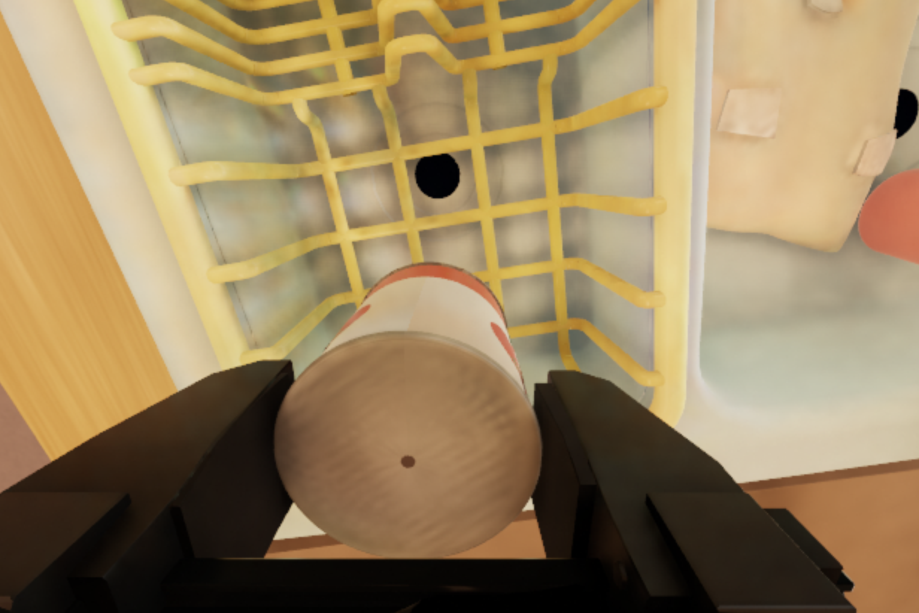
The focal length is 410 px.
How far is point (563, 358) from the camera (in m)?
0.170
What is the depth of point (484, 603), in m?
0.015
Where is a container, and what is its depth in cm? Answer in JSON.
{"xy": [436, 349], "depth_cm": 6.3}
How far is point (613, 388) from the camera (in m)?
0.072
